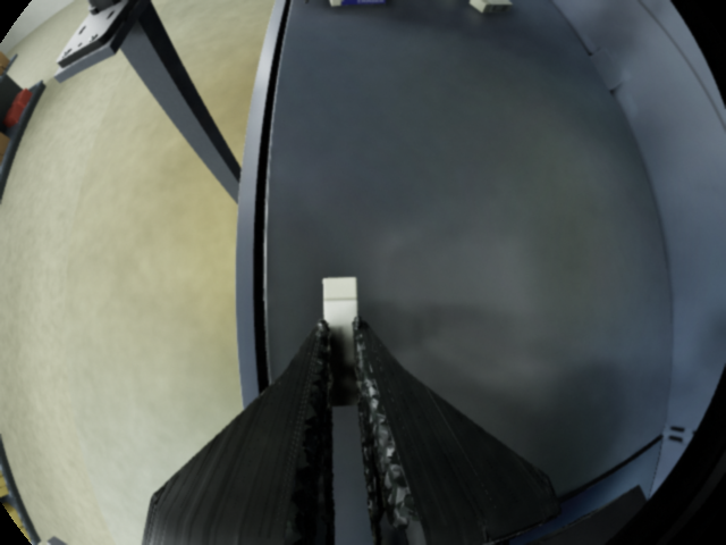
Q: Checking: how far is the spot at pixel 319,162 from my camera right now, in millimeters?
A: 134 millimetres
Q: What is the distance between the camera and the spot at pixel 272,320, in millimeters?
A: 121 millimetres
Q: Measure how far the spot at pixel 573,487 and the spot at pixel 478,354 are from each other. I need it in millimeters.
A: 126 millimetres
Q: Give me the direct distance from the spot at pixel 315,118 to the spot at pixel 319,162. I need it in millimeters.
A: 28 millimetres
Q: In this picture, how far from the camera is the spot at pixel 600,378, in millimeters?
A: 129 millimetres
Q: The spot at pixel 573,487 is how far from the camera, in millimeters?
A: 117 millimetres
Q: Camera-to-spot at pixel 478,354 range, in millimeters?
A: 126 millimetres
Q: How far away does the spot at pixel 315,118 sit from the point where this was shot, in millimeters?
A: 138 millimetres
